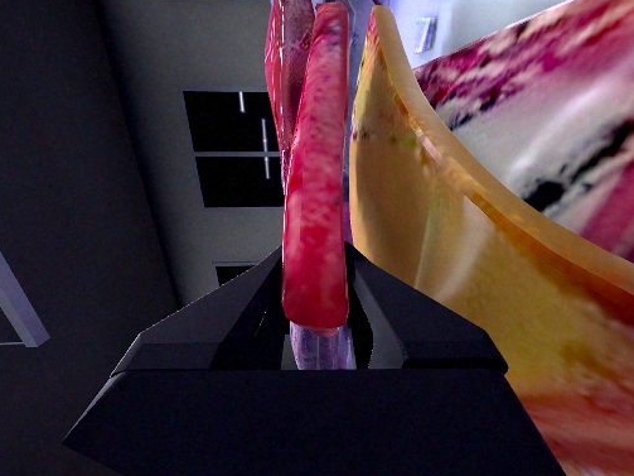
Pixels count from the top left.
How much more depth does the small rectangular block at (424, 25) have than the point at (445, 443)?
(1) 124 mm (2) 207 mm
2
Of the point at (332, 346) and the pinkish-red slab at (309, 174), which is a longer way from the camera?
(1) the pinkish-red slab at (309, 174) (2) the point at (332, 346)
2
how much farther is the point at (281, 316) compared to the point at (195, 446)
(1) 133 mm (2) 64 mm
2
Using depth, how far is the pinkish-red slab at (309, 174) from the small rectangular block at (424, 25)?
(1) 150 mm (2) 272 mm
2
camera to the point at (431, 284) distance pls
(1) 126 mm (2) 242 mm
1
